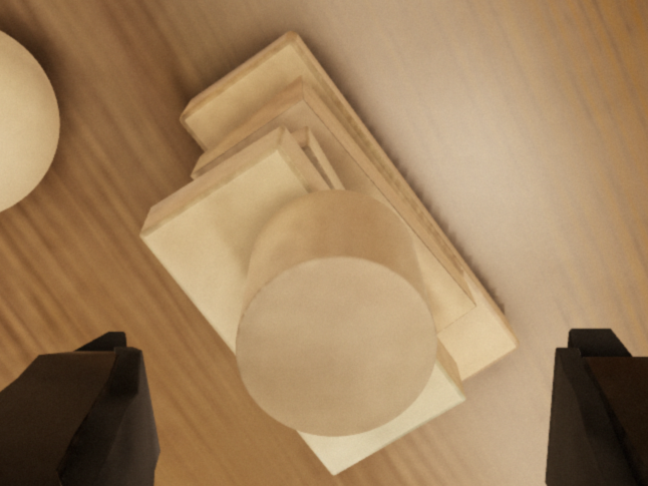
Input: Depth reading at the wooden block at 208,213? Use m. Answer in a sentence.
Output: The distance from the camera to the wooden block at 208,213 is 0.152 metres.
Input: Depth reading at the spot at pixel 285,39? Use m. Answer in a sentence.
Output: The distance from the camera to the spot at pixel 285,39 is 0.186 metres.
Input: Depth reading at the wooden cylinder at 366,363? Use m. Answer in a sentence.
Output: The distance from the camera to the wooden cylinder at 366,363 is 0.129 metres.
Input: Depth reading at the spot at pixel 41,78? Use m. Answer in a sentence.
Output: The distance from the camera to the spot at pixel 41,78 is 0.182 metres.
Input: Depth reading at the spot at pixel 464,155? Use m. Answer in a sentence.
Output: The distance from the camera to the spot at pixel 464,155 is 0.209 metres.
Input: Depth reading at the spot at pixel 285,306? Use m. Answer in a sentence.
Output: The distance from the camera to the spot at pixel 285,306 is 0.126 metres.
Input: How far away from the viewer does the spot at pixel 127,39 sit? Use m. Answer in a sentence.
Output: The image puts the spot at pixel 127,39 at a depth of 0.199 metres.
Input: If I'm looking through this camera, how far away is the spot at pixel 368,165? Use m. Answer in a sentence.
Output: The z-distance from the camera to the spot at pixel 368,165 is 0.189 metres.
